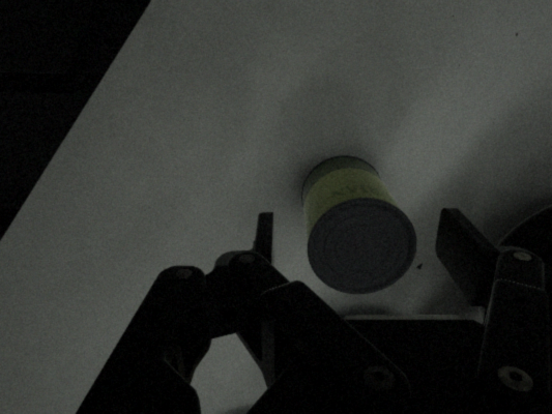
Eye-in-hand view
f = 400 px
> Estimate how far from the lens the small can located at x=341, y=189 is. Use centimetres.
Approx. 17 cm.
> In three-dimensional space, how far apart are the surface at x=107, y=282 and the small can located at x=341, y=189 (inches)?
Approx. 6 in.
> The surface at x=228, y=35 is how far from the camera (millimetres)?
Approx. 188 mm.
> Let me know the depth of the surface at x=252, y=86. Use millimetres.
Approx. 197 mm.
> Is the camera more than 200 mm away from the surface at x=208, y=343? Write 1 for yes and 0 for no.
0
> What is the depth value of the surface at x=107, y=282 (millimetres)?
Approx. 244 mm.
